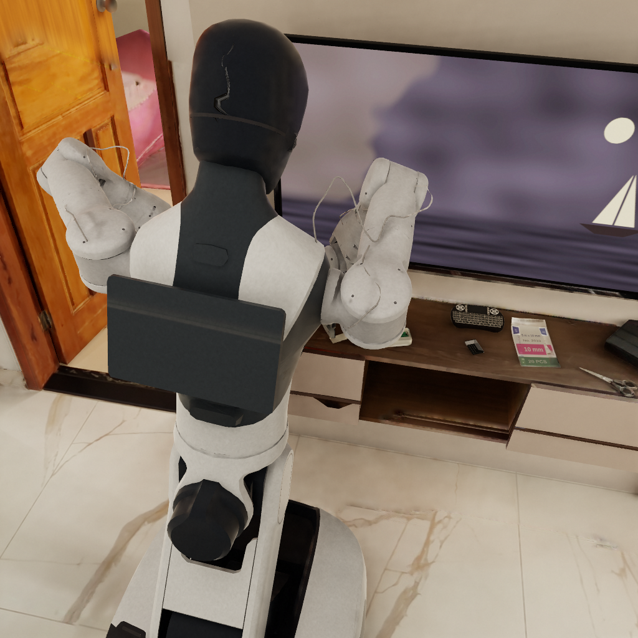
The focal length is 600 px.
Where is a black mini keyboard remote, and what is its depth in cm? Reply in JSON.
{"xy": [466, 319], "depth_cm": 168.3}
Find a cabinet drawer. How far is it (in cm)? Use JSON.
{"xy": [599, 432], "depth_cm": 159.2}
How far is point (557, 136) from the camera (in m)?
1.292
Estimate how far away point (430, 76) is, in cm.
125.6
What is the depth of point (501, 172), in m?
1.374
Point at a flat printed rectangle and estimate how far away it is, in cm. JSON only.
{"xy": [534, 351], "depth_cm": 162.1}
